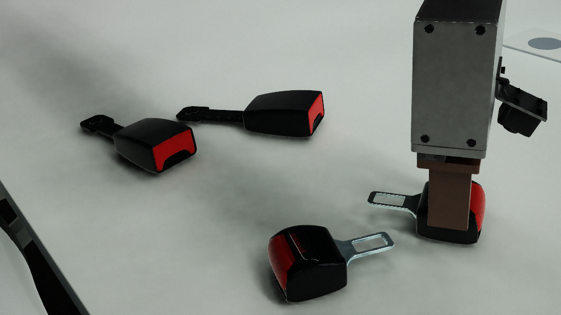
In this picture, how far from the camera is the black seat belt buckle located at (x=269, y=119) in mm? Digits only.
628
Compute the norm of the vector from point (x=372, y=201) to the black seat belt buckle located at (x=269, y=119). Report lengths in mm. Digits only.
169
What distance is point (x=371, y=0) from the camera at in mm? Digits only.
994
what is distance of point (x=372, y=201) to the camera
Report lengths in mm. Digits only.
499
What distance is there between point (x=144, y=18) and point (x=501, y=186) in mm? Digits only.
682
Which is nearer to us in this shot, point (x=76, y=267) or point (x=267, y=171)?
point (x=76, y=267)
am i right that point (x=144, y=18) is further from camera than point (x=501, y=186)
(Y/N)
Y
